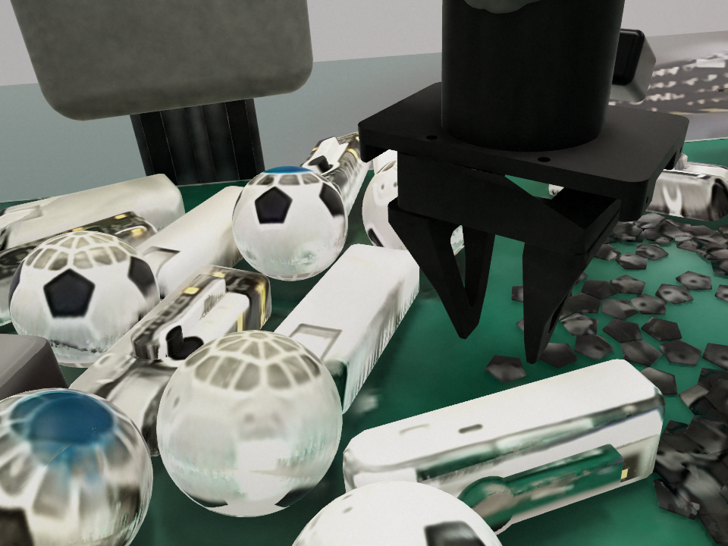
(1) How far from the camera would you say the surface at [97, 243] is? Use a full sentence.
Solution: The estimated depth of the surface at [97, 243] from the camera is 281 mm.
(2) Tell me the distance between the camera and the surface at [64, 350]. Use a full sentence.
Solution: The surface at [64, 350] has a depth from the camera of 274 mm.
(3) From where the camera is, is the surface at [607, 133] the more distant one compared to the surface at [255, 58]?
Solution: Nope.
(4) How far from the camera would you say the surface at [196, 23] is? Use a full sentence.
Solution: The camera depth at the surface at [196, 23] is 374 mm.
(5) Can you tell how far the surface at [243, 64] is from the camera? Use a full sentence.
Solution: The distance from the camera to the surface at [243, 64] is 393 mm.
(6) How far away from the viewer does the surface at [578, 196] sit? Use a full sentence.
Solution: The camera's distance to the surface at [578, 196] comes out to 218 mm.
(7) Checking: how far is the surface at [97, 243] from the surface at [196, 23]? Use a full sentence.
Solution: The segment joining the surface at [97, 243] and the surface at [196, 23] has a length of 165 mm.
